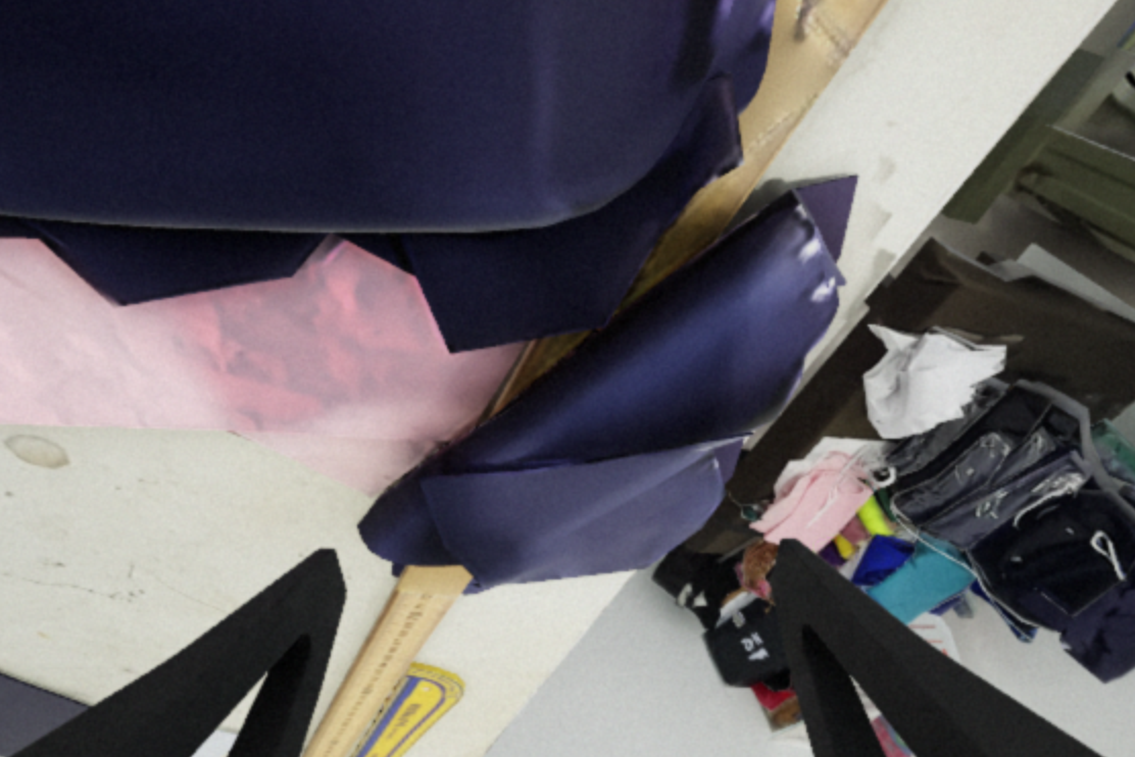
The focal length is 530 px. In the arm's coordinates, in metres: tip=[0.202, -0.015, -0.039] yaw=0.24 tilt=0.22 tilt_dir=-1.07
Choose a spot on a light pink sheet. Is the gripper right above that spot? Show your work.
Light pink sheet: at (9, 307)
Where the gripper would land: (550, 370)
Offset right in the image ≈ -0.134 m
Offset up in the image ≈ 0.028 m
Image right, in the arm's axes = (cos(yaw), sin(yaw)) = (cos(0.24), sin(0.24)) = (0.971, 0.238)
Image up, in the arm's axes = (-sin(yaw), cos(yaw)) = (-0.238, 0.971)
Move = offset right × image right + offset up × image up = -0.134 × (0.971, 0.238) + 0.028 × (-0.238, 0.971) = (-0.137, -0.005) m
Target = tip + move = (0.202, -0.015) + (-0.137, -0.005) = (0.065, -0.020) m
Distance to move = √((-0.137)² + (-0.005)²) = 0.137 m
Lined up (within 0.02 m)? 0.137 ≥ 0.02, so no
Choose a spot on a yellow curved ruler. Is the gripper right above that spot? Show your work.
Yellow curved ruler: at (411, 709)
Where the gripper would land: (550, 370)
Offset right in the image ≈ -0.097 m
Offset up in the image ≈ -0.289 m
Image right, in the arm's axes = (cos(yaw), sin(yaw)) = (cos(0.24), sin(0.24)) = (0.971, 0.238)
Image up, in the arm's axes = (-sin(yaw), cos(yaw)) = (-0.238, 0.971)
Move = offset right × image right + offset up × image up = -0.097 × (0.971, 0.238) + (-0.289) × (-0.238, 0.971) = (-0.025, -0.304) m
Target = tip + move = (0.202, -0.015) + (-0.025, -0.304) = (0.177, -0.319) m
Distance to move = √((-0.025)² + (-0.304)²) = 0.305 m
Lined up (within 0.02 m)? 0.305 ≥ 0.02, so no
